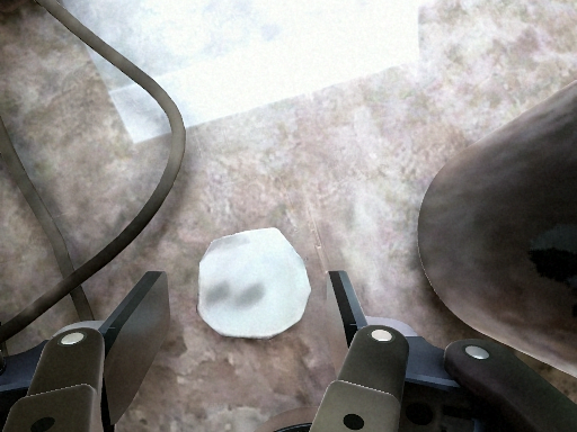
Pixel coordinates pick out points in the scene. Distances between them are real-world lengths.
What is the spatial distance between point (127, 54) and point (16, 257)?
0.300 ft

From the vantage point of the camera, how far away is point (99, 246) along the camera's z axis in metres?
0.15

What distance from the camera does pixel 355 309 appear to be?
0.10m

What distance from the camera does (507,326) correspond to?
10.1 cm

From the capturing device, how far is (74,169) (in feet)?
0.50

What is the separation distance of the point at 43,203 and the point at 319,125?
0.11 meters

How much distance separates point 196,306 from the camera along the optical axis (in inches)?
5.76

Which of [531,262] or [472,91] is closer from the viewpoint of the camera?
[531,262]

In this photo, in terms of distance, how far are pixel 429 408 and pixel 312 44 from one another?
0.14m

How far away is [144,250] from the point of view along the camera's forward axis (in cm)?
15.1

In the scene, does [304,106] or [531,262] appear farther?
[304,106]

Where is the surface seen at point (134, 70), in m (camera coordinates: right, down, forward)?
(-0.056, -0.053, 0.142)

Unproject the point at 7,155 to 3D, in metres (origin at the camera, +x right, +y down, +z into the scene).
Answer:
(-0.106, -0.023, 0.146)

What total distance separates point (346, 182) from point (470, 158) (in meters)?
0.05

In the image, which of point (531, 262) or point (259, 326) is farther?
point (259, 326)

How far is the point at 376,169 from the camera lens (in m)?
0.15

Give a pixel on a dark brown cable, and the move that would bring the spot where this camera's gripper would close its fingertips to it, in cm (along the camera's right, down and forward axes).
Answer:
(172,170), offset (-2.8, -4.3, 0.3)

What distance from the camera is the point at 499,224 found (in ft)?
0.29
